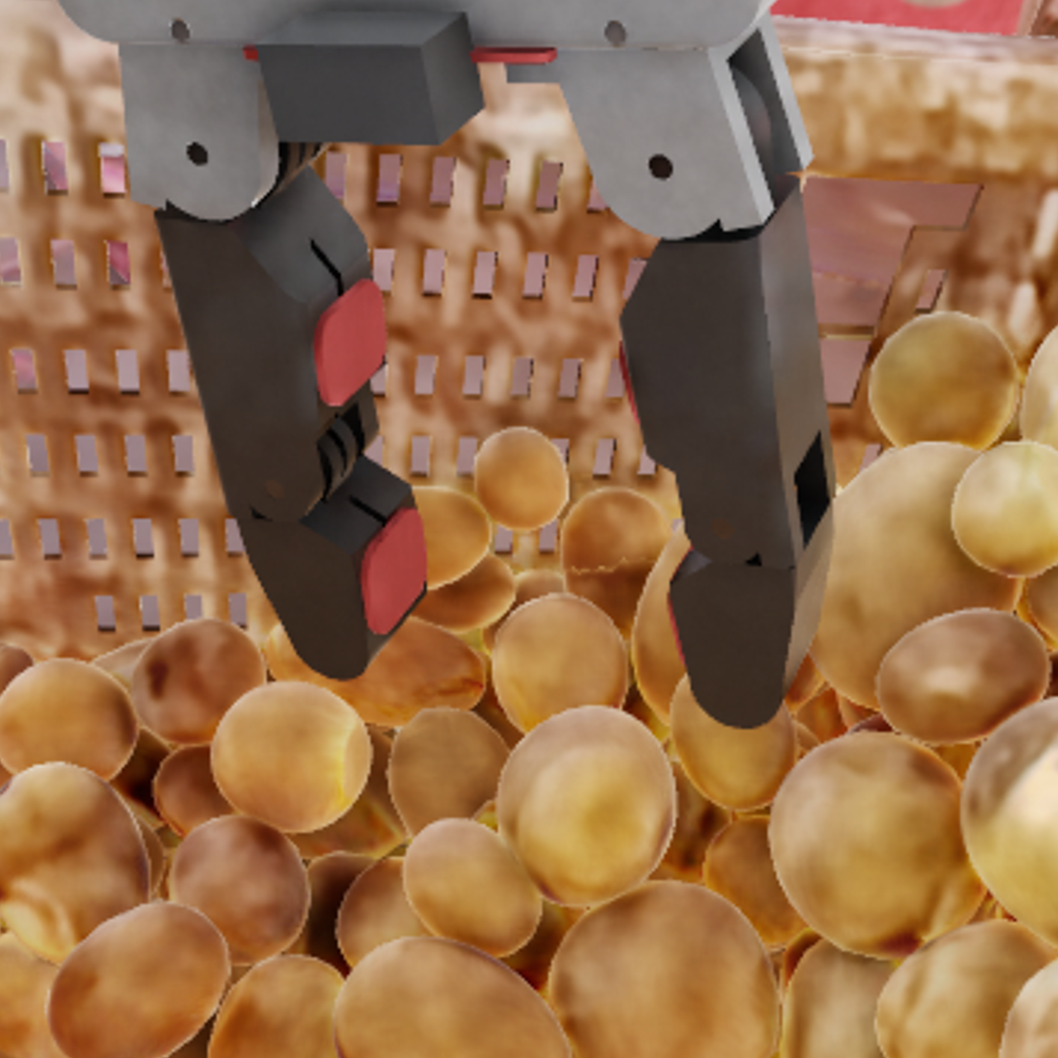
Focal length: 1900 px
Can I get the width of the potato at (600, 766)?
=> 5.6 centimetres.
